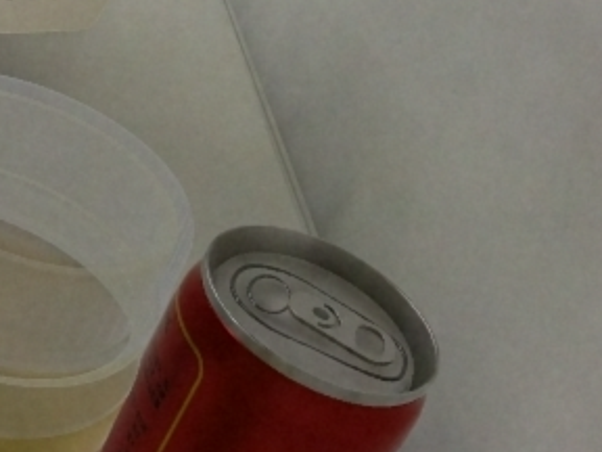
Input: Distance from camera to pixel (327, 86) minus distance to pixel (544, 352): what is it (cm)? Tell me briefly.
Output: By about 21.9 centimetres.
Input: Distance from camera to pixel (130, 118) minus distance to pixel (419, 162): what is it (cm)? Tell me briefly.
Output: By about 9.0 centimetres.
Input: Distance from camera to pixel (325, 201) minus distance to pixel (500, 323): what is it (cm)? Tell me briefly.
Output: By about 15.8 centimetres.
Input: From where this photo was taken, how far away is pixel (513, 88) (cm)? Tell me briefly.
Output: Roughly 47.9 centimetres.
